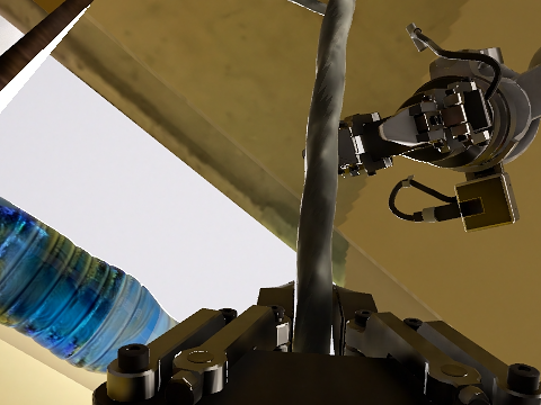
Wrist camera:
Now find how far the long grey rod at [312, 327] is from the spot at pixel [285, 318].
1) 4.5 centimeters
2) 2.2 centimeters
1
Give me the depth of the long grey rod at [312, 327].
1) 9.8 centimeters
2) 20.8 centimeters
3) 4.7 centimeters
2
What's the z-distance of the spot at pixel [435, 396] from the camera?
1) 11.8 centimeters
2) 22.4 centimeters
1
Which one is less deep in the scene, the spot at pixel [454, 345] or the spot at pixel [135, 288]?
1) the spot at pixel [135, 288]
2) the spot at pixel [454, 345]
2
